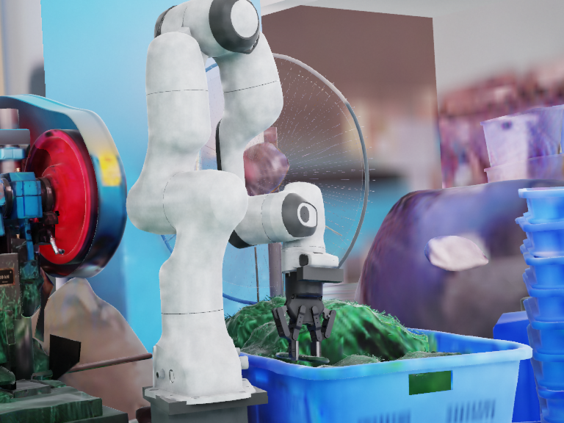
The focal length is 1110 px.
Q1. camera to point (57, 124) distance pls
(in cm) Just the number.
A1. 264

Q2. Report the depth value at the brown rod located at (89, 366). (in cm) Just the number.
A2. 260

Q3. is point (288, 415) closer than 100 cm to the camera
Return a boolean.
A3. False

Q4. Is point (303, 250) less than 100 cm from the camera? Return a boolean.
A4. False

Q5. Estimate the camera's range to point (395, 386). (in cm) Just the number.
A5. 203

